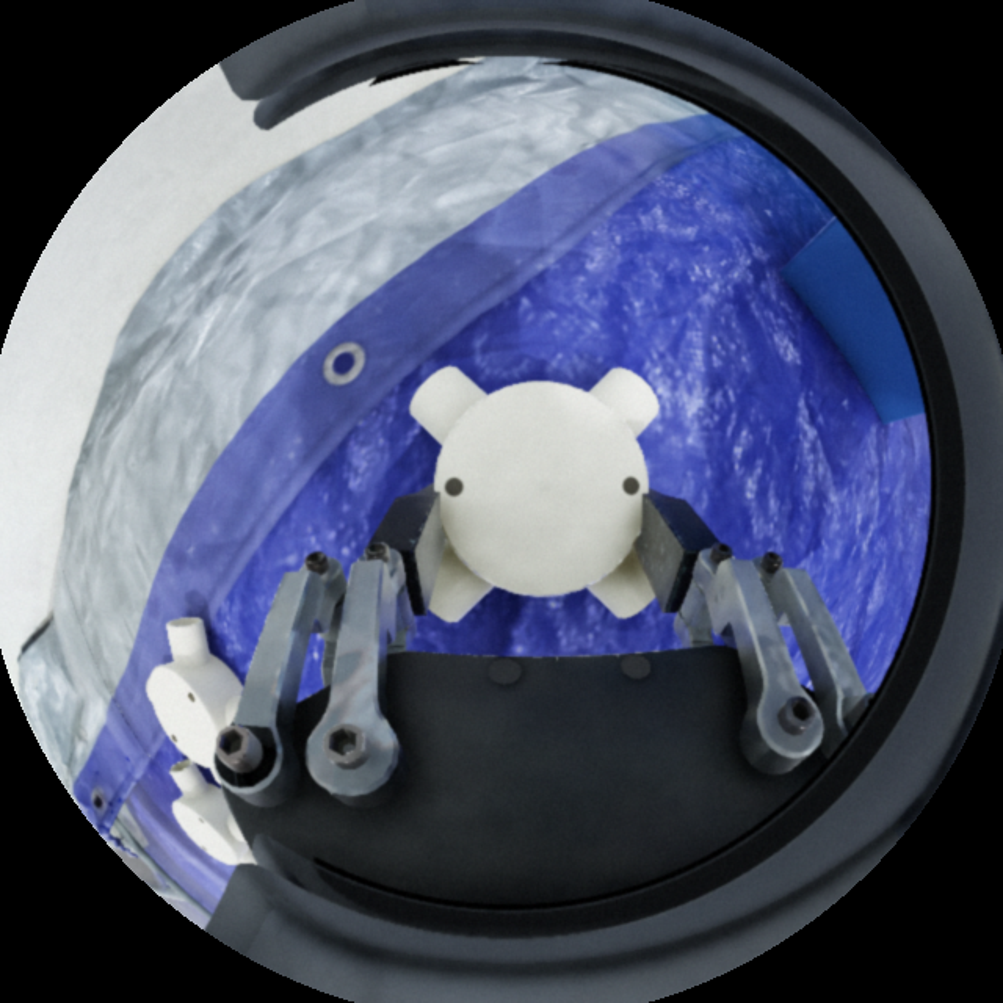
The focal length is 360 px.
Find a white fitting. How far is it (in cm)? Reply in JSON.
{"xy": [536, 508], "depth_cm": 10.5}
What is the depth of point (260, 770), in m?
0.03
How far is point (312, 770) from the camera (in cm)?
2.6
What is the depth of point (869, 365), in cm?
13.7
